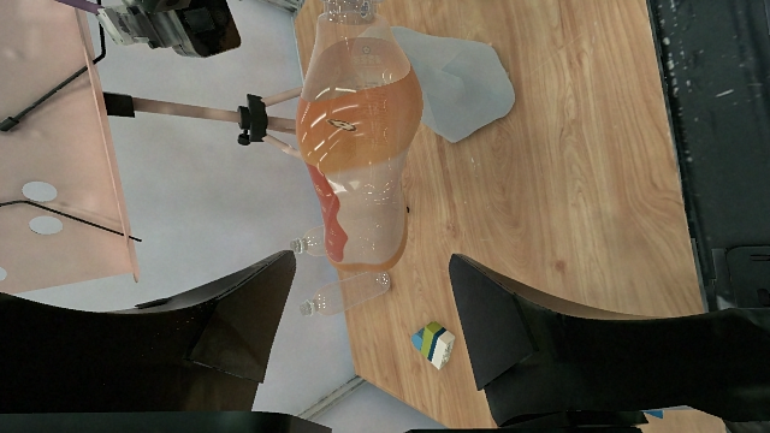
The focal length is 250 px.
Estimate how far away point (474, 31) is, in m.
0.39
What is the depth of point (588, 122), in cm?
30.1
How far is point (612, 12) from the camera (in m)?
0.28
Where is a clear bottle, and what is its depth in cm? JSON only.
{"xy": [371, 284], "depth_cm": 55.6}
